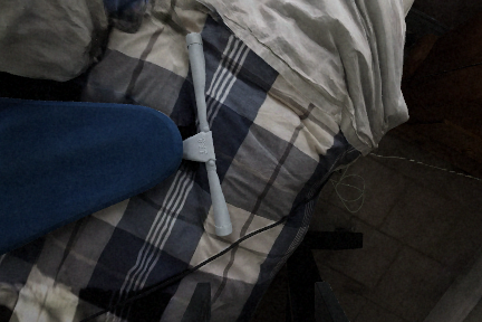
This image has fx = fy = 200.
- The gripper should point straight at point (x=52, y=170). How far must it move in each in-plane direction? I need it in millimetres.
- Left 343 mm and up 53 mm
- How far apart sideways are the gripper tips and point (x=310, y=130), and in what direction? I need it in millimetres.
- Right 96 mm
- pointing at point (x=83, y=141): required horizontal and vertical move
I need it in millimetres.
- Left 288 mm and up 101 mm
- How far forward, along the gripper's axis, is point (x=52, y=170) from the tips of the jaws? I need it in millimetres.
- ~216 mm
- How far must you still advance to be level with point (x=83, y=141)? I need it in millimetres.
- ~213 mm
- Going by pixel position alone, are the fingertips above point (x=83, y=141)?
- No
